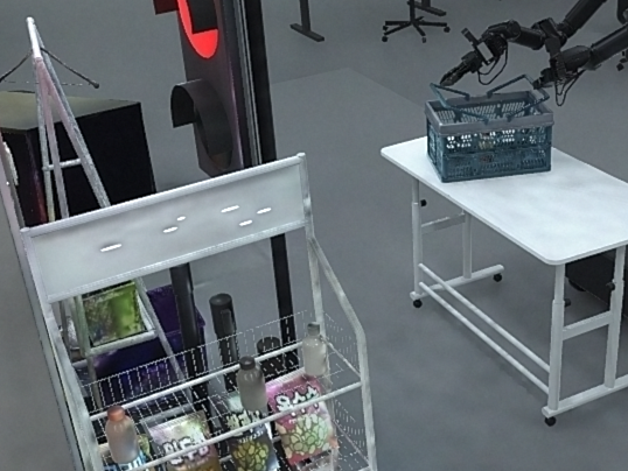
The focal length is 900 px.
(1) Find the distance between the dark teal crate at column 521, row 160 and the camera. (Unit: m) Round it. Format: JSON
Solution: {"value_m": 3.5}
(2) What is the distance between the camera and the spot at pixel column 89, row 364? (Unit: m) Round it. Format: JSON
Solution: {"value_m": 3.2}
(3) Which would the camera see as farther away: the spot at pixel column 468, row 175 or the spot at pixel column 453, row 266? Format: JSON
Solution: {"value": "spot at pixel column 453, row 266"}
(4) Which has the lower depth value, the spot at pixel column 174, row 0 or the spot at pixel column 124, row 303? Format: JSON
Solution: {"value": "spot at pixel column 174, row 0"}
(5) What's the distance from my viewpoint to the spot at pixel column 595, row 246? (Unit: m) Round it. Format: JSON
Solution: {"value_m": 2.9}
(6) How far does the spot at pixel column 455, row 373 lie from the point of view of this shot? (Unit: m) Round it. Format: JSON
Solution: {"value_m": 3.7}
